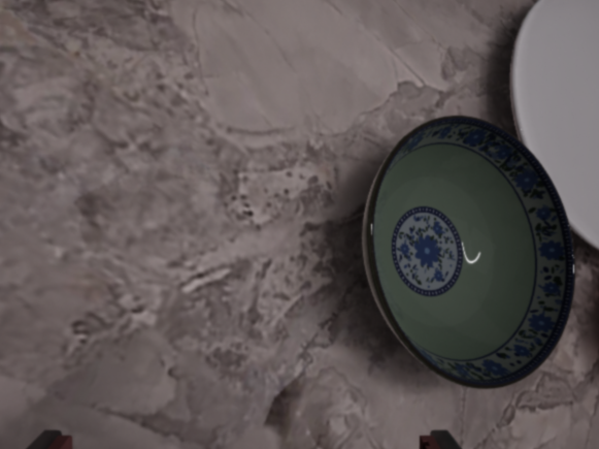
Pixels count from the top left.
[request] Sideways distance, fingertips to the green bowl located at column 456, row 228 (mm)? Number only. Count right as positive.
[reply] 129
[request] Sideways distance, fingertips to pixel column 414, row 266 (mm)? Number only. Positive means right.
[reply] 96
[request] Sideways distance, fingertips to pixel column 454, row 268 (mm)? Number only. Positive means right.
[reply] 125
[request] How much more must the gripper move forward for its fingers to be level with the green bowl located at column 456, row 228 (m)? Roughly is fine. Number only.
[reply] 0.20
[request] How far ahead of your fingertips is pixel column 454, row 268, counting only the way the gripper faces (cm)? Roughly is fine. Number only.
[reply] 20
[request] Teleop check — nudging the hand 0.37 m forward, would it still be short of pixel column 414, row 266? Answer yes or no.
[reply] no
